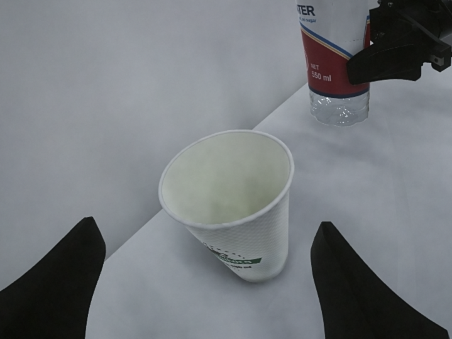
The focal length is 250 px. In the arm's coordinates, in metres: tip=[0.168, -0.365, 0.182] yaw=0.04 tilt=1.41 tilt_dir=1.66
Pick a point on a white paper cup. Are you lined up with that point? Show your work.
White paper cup: at (235, 172)
Where the gripper would land if lowered vertically: (259, 309)
Gap right in the picture ≈ 0.002 m
Gap up in the picture ≈ 0.091 m
Picture right, in the arm's axes = (cos(yaw), sin(yaw)) = (cos(0.04), sin(0.04)) = (0.999, 0.040)
Picture up, in the arm's axes = (-sin(yaw), cos(yaw)) = (-0.040, 0.999)
Move = gap right × picture right + gap up × picture up = 0.002 × (0.999, 0.040) + 0.091 × (-0.040, 0.999) = (-0.002, 0.091) m
Target = tip + move = (0.168, -0.365) + (-0.002, 0.091) = (0.166, -0.274) m
Distance to move = √((-0.002)² + 0.091²) = 0.091 m
Lined up (within 0.02 m)? 0.091 ≥ 0.02, so no
